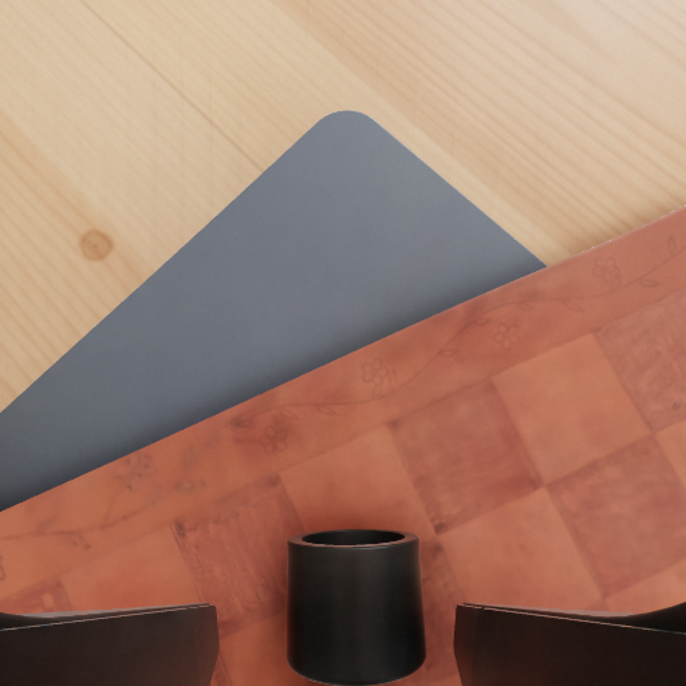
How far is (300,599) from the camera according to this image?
0.328 ft

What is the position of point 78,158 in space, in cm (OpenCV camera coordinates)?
(-8.1, -5.7, 15.7)

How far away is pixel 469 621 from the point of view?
0.094 m

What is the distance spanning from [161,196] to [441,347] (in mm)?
94

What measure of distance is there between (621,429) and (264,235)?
108mm

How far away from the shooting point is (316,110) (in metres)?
0.157

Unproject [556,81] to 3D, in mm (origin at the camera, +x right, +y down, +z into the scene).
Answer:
(65, -80, 156)

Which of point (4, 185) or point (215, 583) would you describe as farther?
point (4, 185)

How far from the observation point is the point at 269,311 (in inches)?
5.58

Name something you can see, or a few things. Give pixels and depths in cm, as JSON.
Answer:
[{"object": "black cylinder", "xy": [361, 626], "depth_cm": 9.5}]

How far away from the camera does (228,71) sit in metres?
0.161

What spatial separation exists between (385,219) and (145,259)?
0.231 ft

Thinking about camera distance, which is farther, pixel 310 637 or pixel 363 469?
pixel 363 469

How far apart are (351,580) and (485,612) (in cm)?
2.5

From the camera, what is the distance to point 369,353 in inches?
5.23

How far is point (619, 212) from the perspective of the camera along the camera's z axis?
14.6 cm

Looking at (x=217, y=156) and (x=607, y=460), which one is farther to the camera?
(x=217, y=156)

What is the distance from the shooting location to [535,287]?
0.136m
